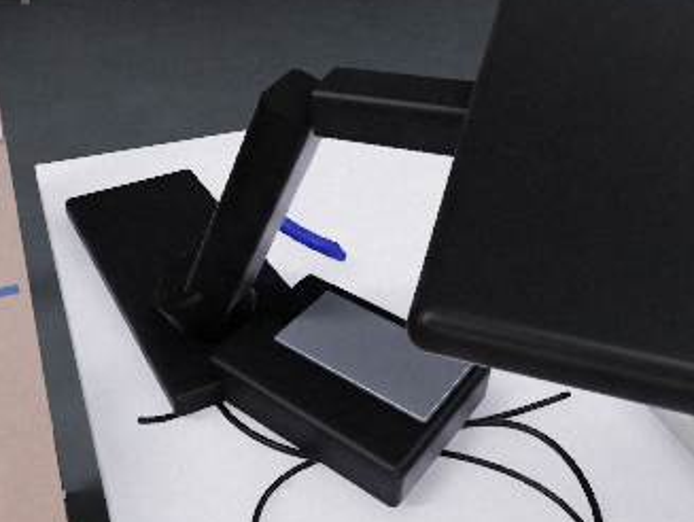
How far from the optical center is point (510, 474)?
53.6 cm

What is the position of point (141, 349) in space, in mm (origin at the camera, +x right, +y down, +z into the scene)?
(-148, 63, 588)

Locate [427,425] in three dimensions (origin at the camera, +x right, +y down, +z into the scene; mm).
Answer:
(46, 97, 521)

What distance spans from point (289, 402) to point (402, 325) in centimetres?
10.7

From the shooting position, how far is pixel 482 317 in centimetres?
26.7

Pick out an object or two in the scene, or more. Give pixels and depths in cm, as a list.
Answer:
- black rectangular box (353, 340): 56.8 cm
- black rectangular panel (576, 249): 29.9 cm

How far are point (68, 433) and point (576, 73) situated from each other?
115.5 centimetres

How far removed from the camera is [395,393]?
0.534 meters

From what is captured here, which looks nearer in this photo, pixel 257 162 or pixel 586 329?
pixel 586 329

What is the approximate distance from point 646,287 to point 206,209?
482mm

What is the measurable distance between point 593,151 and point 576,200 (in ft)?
0.134

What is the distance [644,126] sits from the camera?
37.5cm

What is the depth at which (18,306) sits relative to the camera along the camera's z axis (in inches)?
19.10

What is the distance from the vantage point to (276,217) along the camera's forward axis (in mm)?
518

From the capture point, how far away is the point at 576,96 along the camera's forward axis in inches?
15.58

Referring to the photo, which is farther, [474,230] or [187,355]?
[187,355]

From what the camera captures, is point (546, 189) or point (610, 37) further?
point (610, 37)

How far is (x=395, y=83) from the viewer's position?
1.454ft
